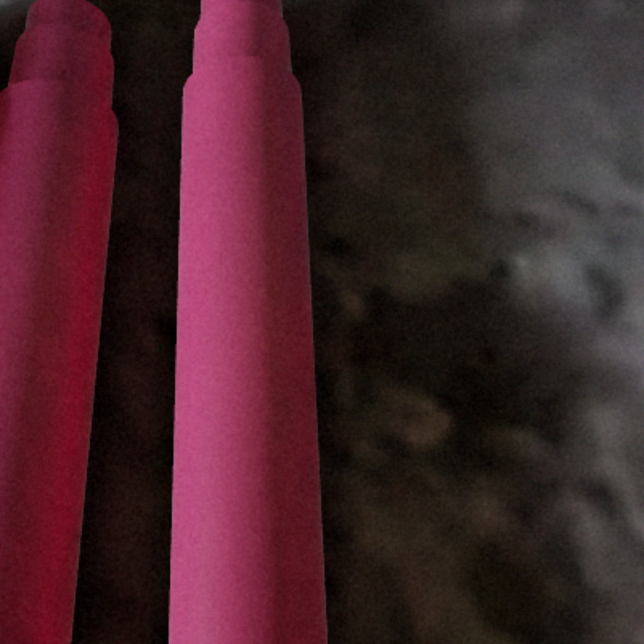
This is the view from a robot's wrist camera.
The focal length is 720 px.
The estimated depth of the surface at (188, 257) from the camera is 13 cm.
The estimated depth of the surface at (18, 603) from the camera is 10 cm.
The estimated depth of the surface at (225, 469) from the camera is 11 cm.
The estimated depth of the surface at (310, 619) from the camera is 11 cm.
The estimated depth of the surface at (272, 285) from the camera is 12 cm.
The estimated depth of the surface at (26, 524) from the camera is 10 cm.
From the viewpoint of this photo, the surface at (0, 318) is 11 cm away.
